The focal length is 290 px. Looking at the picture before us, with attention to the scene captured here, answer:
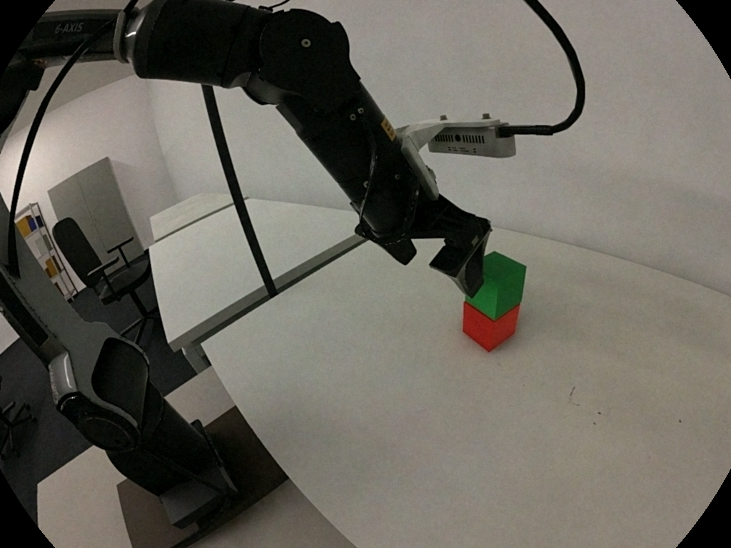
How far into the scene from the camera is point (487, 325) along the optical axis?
0.297 metres

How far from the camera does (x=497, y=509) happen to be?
0.160 meters

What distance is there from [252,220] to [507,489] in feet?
3.515

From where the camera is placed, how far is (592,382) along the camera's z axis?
9.13 inches

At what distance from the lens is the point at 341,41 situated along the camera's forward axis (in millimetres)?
127

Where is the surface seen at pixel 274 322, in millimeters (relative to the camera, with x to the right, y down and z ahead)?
(-147, 79, 442)

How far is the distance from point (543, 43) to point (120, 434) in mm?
748

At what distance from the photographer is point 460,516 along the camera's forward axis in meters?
0.164

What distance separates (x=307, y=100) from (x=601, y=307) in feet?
1.458

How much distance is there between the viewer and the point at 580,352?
10.61 inches

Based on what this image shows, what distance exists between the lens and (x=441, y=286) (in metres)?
0.445

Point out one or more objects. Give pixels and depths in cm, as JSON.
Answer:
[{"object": "red cube", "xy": [494, 333], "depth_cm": 29.8}]

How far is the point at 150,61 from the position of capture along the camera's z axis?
92 mm

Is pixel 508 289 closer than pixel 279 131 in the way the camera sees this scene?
Yes

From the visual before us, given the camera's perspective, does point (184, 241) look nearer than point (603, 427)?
No

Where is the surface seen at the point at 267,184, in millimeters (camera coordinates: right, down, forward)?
(-486, -444, 1310)

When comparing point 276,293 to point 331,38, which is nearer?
point 331,38

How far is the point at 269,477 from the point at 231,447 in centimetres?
6.9
